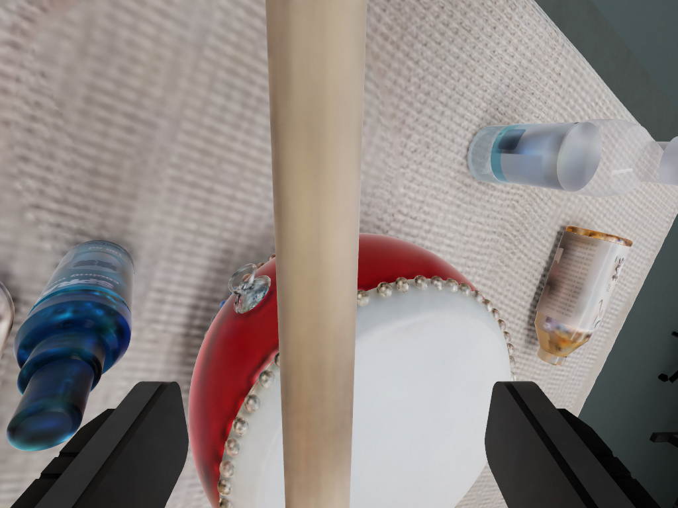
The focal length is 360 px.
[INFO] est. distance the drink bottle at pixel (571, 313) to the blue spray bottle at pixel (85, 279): 47 cm
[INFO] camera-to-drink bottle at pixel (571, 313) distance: 43 cm
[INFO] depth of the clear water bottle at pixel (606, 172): 25 cm
